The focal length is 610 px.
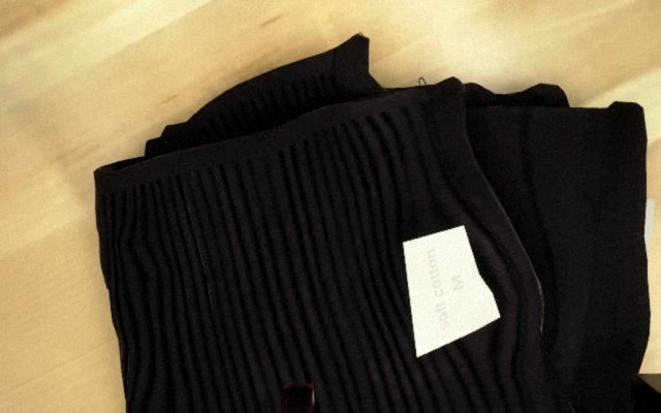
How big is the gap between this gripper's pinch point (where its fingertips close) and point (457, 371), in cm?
6.9

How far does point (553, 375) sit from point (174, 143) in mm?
173

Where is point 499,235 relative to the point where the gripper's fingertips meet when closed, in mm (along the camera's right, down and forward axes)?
(26, -41, 57)

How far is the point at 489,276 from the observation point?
22.5 cm

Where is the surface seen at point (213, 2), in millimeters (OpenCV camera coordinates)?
(-47, -83, 246)

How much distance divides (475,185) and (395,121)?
3.7 cm

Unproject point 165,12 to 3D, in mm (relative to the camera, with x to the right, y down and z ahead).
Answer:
(-67, -79, 247)

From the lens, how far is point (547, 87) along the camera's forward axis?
0.234 meters

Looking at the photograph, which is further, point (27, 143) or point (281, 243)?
point (27, 143)

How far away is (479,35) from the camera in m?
0.246

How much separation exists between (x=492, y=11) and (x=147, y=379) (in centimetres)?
20.0

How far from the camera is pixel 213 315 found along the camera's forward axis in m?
0.232

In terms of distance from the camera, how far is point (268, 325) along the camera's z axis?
0.736 ft

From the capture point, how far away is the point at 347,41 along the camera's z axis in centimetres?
21.9

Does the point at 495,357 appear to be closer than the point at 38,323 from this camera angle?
Yes

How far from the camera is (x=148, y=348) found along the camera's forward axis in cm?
23.5

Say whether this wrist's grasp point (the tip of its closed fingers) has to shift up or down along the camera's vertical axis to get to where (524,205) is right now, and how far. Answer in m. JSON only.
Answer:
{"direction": "up", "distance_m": 0.052}

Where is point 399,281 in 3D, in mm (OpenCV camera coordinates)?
(27, 29, 237)

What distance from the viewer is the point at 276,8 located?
24.6 cm

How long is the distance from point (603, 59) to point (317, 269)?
14.4 centimetres

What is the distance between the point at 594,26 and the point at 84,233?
22.8 centimetres

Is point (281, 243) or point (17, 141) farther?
point (17, 141)

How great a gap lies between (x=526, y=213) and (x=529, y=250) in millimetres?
16

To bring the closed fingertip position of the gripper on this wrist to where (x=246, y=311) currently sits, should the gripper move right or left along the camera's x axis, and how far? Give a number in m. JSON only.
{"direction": "left", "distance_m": 0.067}

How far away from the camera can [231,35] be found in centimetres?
24.8
